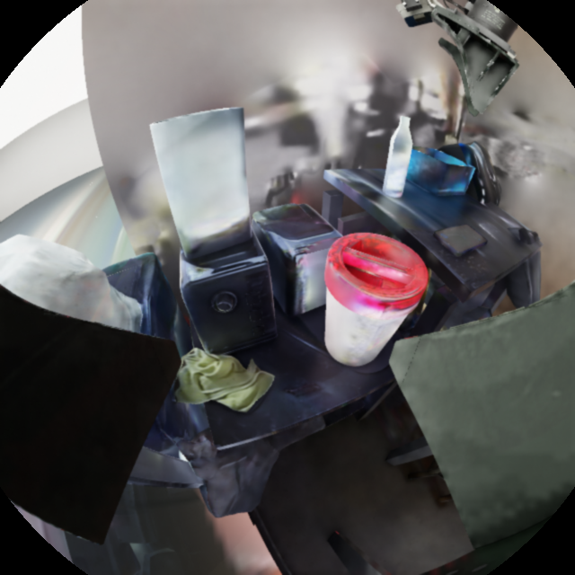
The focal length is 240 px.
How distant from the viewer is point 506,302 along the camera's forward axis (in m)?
1.058

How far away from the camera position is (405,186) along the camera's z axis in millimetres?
631

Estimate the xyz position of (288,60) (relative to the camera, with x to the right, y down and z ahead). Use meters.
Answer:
(0.004, -0.724, 0.528)

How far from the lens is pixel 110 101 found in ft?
1.331

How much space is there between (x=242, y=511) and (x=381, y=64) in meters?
1.505

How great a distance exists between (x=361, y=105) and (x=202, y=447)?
1146mm

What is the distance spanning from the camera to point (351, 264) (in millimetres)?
387

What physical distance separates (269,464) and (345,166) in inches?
42.60

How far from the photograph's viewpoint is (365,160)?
2.958ft

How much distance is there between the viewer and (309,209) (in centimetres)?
61.2

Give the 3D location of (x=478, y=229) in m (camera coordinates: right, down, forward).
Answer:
(0.508, -0.154, 0.488)

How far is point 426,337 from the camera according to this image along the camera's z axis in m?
0.064

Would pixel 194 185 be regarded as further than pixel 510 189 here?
No

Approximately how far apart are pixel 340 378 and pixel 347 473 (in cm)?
65.2

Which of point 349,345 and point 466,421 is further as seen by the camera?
point 349,345

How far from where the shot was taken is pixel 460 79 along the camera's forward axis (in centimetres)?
70.5

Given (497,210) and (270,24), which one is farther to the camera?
(497,210)
